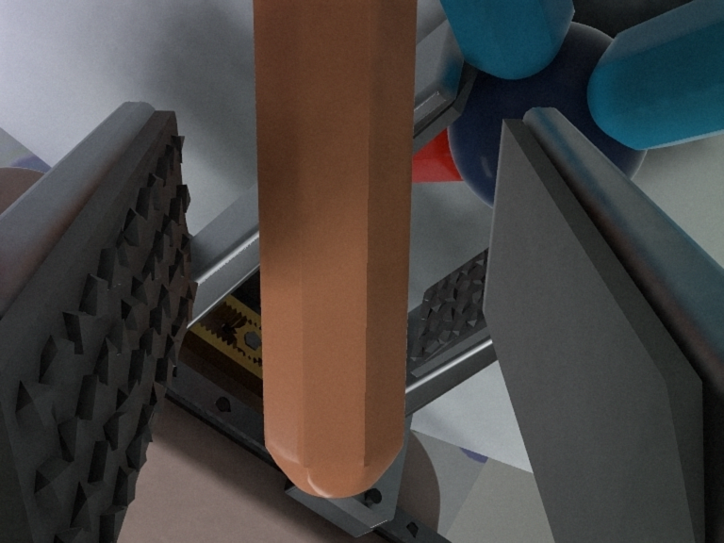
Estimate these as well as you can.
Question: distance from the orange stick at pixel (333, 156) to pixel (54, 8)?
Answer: About 22 centimetres, straight-line.

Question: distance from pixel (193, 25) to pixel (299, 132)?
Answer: About 15 centimetres, straight-line.

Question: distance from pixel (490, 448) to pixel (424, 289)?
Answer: About 21 centimetres, straight-line.

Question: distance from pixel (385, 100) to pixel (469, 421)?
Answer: About 37 centimetres, straight-line.

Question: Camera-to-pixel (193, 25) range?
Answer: 21 centimetres from the camera.

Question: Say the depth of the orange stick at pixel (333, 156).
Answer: Its depth is about 8 centimetres.

